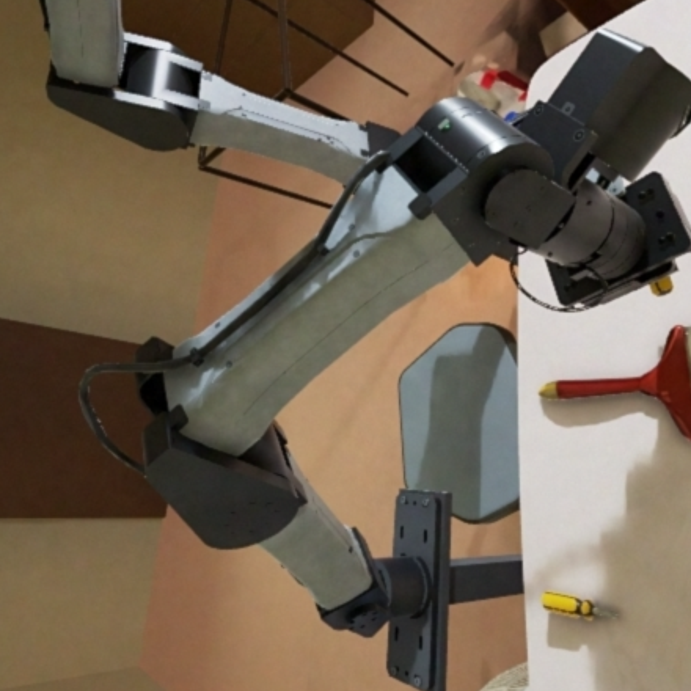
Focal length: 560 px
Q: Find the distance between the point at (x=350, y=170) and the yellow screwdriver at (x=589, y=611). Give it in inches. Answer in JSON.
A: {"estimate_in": 20.4}
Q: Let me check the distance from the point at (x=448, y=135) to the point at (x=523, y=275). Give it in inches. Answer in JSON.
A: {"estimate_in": 15.2}
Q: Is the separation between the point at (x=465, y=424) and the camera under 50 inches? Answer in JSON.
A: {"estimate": true}
